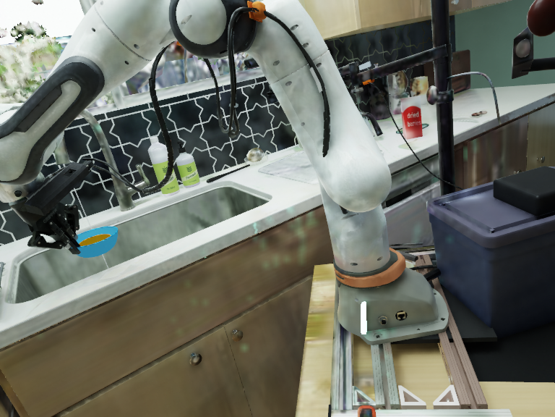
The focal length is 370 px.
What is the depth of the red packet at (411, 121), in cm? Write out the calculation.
True size ≈ 15.6 cm
Edges: (410, 97), (413, 138)
Size in pixels = √((413 - 410)² + (138 - 97)²) = 41 px
Distance = focal length × true size / size in pixels = 370 × 15.6 / 41 = 140.8 cm
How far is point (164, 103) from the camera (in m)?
1.403
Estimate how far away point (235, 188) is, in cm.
137.4
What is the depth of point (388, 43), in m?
1.935
